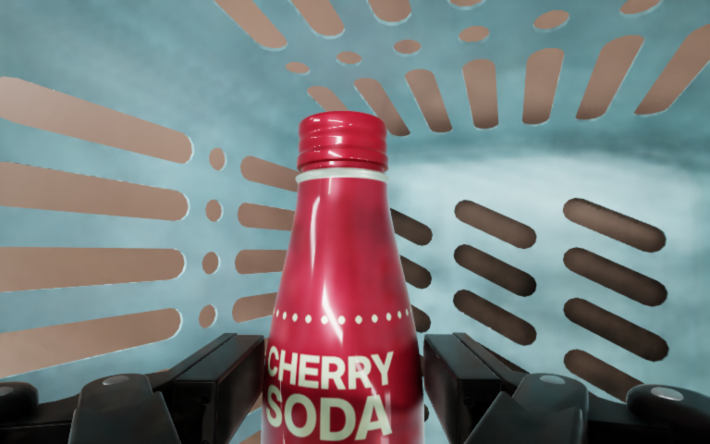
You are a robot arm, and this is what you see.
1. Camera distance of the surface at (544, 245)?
6.4 in
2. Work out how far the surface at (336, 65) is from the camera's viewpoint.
4.7 in
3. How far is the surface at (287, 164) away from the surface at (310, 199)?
2.3 in
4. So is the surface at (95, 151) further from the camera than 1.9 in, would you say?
Yes
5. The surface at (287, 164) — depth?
6.6 in
